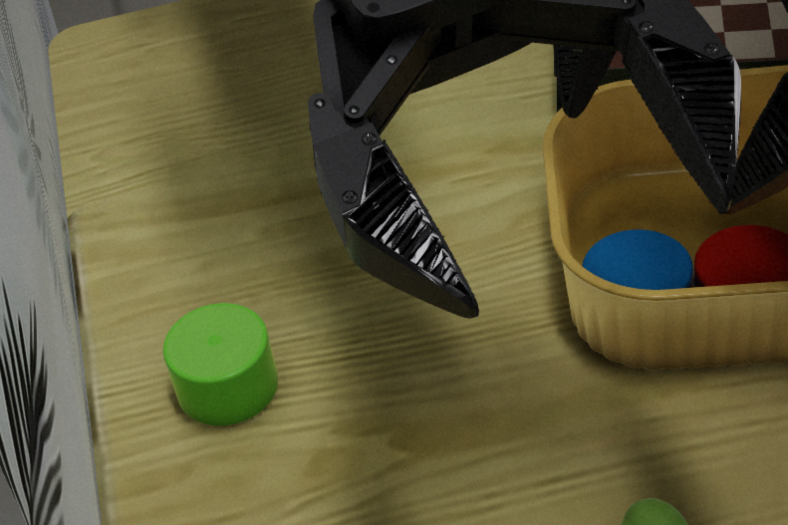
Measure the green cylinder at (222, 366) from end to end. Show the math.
Real span ≈ 6.3 cm
Opposite edges: (203, 307), (241, 422)
Span in pixels = √((241 − 203)² + (422 − 307)²) = 121 px
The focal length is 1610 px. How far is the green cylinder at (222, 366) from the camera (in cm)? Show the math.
Distance = focal length × real span ÷ span in pixels = 1610 × 6.3 ÷ 121 = 83.8 cm
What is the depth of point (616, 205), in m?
0.887
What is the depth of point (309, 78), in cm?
101.6
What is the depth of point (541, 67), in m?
0.985
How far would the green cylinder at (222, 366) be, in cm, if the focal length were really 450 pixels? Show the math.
Distance = focal length × real span ÷ span in pixels = 450 × 6.3 ÷ 121 = 23.4 cm
